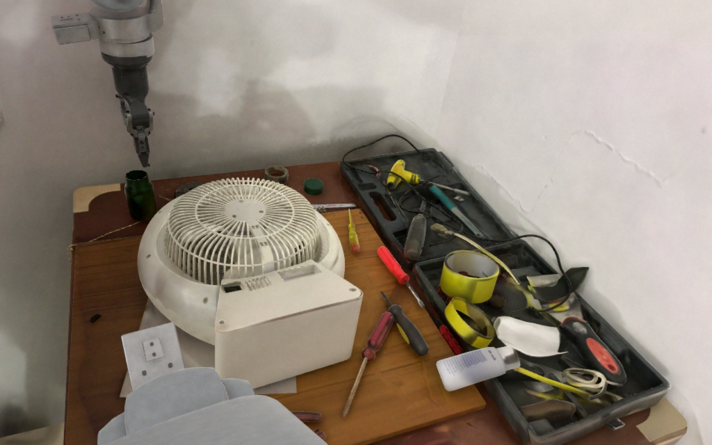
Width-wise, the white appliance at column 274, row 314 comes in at 260 mm.
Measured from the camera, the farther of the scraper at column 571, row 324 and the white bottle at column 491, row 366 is the scraper.
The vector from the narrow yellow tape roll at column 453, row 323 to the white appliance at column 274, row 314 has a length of 279 mm.
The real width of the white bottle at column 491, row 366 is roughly 40 mm.
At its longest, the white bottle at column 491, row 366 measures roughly 84 mm.
